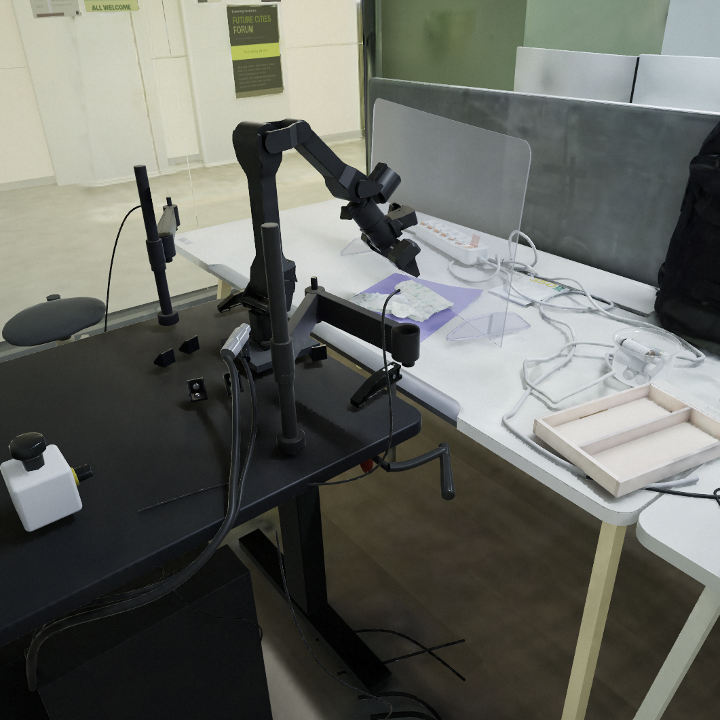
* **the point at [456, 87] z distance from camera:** 1.88 m
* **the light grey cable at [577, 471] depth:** 0.96 m
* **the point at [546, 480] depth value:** 0.97 m
